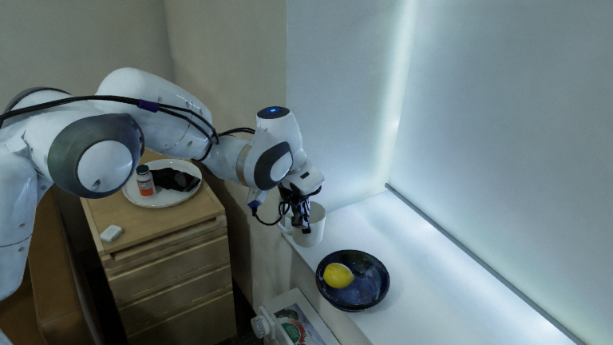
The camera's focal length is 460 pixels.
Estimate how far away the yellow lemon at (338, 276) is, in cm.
114.1
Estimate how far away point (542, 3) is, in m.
0.888
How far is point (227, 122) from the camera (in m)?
1.535
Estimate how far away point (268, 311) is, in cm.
132.1
